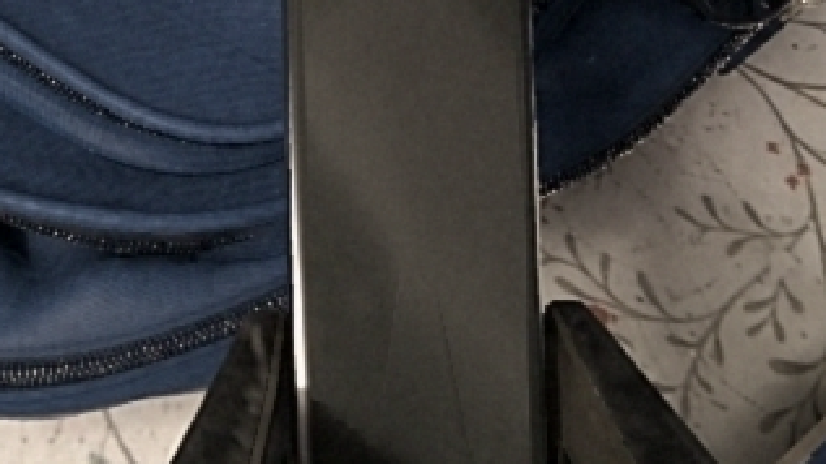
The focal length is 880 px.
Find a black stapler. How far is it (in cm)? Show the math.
Location: (428, 113)
Endpoints: (286, 228), (539, 219)
Apparent span = √((539 - 286)² + (228 - 219)²) = 253 px
Real span ≈ 2.6 cm
Depth = focal length · real span / apparent span = 880 · 2.6 / 253 = 9.0 cm
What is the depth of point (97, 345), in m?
0.181
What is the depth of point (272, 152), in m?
0.197
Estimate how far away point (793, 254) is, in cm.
24.0
